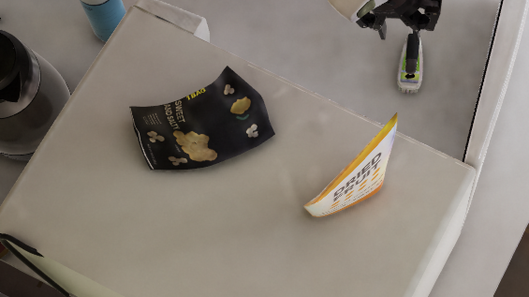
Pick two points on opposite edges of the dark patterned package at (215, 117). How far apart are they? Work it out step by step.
True size ~ 16.9 cm
Edges: (141, 149), (262, 98)
Apparent size = sqrt((262 - 141)**2 + (149 - 98)**2) = 131 px
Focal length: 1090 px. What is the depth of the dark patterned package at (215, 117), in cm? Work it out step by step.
Depth = focal length * true size / apparent size = 1090 * 16.9 / 131 = 140.6 cm
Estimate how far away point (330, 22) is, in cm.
184.3
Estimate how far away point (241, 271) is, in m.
1.393
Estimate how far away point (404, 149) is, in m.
1.443
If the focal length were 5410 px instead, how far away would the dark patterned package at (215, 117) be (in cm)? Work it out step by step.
Depth = focal length * true size / apparent size = 5410 * 16.9 / 131 = 697.9 cm
